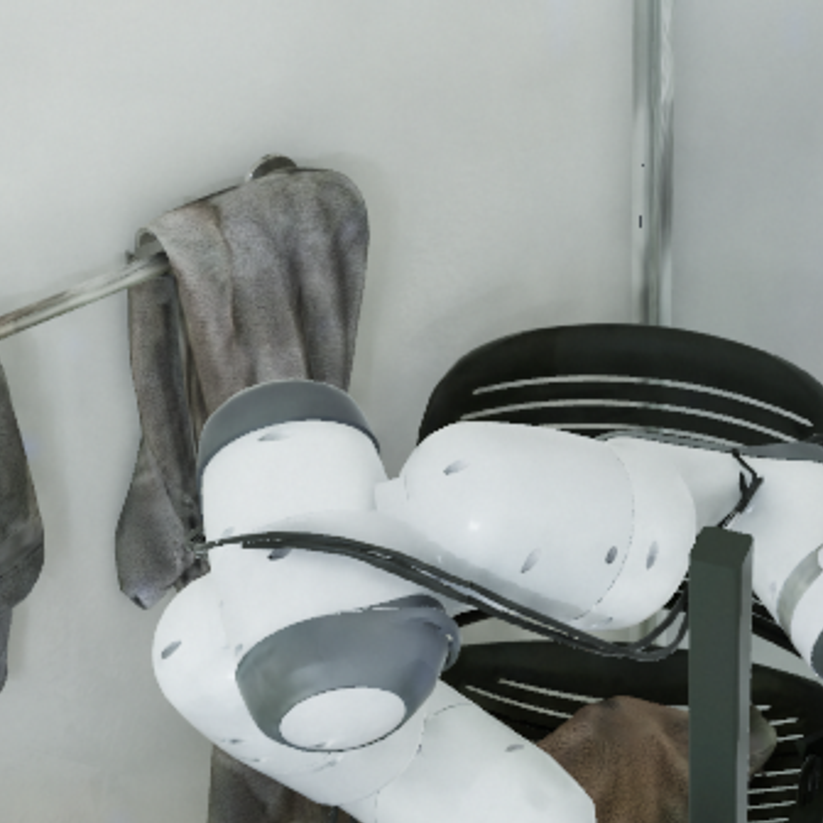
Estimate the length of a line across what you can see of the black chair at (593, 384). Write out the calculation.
Actual size ~ 38.4 cm
Edges: (438, 384), (822, 386)
Size in the image = sqrt((822 - 438)**2 + (386 - 384)**2) = 384 px
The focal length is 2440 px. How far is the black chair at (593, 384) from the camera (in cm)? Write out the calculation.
Distance from the camera = focal length * actual size / size in the image = 2440 * 38.4 / 384 = 244.0 cm
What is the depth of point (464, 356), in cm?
245.2
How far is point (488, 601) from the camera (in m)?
1.365
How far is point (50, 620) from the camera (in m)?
2.381
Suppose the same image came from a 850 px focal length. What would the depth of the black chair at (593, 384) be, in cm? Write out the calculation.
Distance from the camera = focal length * actual size / size in the image = 850 * 38.4 / 384 = 85.0 cm
